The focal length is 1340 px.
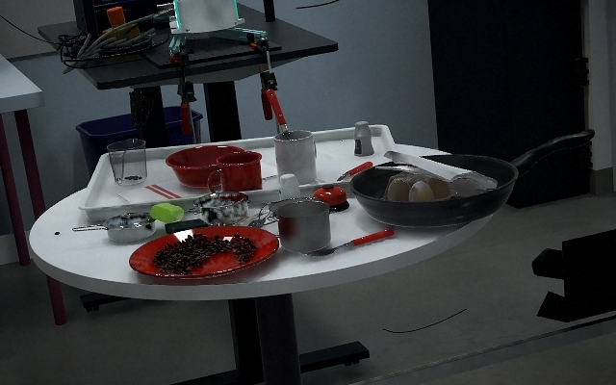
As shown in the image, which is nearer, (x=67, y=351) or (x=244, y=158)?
(x=244, y=158)

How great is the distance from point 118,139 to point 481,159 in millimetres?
2207

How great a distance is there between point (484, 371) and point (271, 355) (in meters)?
0.985

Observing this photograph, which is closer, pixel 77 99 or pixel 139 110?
pixel 139 110

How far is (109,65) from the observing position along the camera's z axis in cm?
327.8

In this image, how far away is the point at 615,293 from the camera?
2265 millimetres

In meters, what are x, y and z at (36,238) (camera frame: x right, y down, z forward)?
(-0.517, 0.087, 2.543)

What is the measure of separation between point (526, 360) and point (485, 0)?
1.581m

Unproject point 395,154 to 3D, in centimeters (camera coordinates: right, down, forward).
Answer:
(15.6, -6.8, 239.2)

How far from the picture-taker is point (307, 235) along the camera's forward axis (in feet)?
7.490

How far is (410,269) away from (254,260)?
2110 millimetres

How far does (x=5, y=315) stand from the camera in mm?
4261

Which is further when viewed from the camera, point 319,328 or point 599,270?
point 319,328

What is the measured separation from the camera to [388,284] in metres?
4.182

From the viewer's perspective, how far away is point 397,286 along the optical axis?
4.157 metres

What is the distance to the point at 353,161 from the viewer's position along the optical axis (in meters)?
2.829

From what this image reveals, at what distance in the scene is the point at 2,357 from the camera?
154.28 inches

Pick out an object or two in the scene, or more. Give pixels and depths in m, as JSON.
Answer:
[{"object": "red large plate", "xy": [266, 247], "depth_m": 2.292}, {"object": "knife", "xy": [282, 121], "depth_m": 2.733}, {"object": "red mug", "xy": [232, 166], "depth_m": 2.590}]
